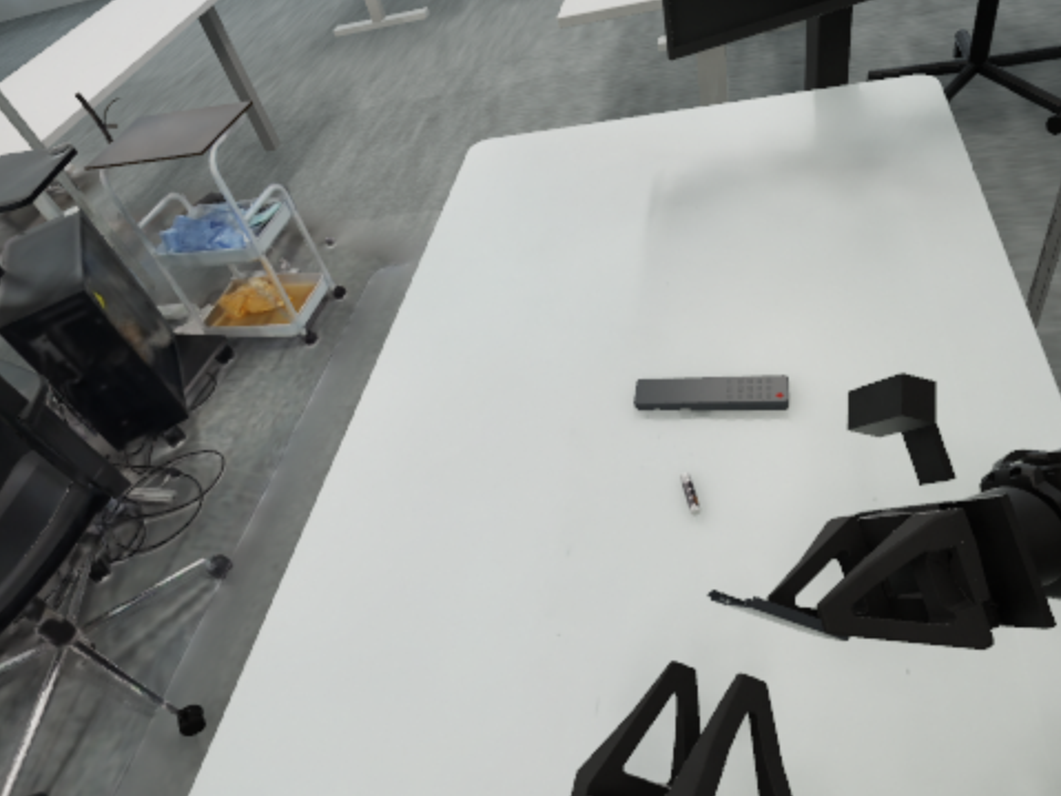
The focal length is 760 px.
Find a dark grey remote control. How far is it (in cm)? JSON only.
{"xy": [698, 393], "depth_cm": 78.0}
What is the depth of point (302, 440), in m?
2.16
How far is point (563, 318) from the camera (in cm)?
94.1
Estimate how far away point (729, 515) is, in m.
0.69
